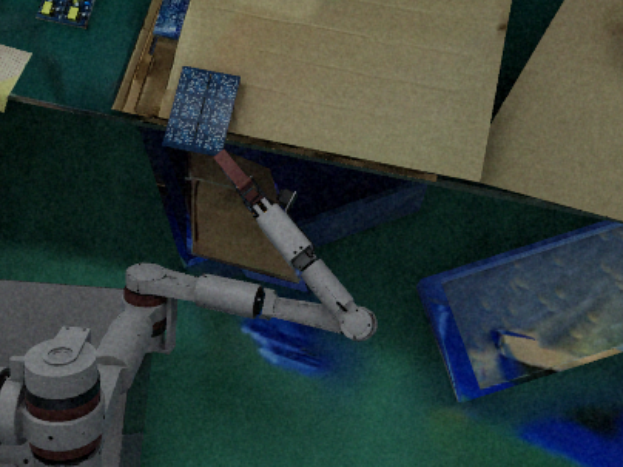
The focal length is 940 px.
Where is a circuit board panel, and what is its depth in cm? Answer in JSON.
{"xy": [215, 102], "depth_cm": 147.3}
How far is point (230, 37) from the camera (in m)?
1.52
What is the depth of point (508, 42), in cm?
157.5
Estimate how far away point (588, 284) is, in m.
2.17
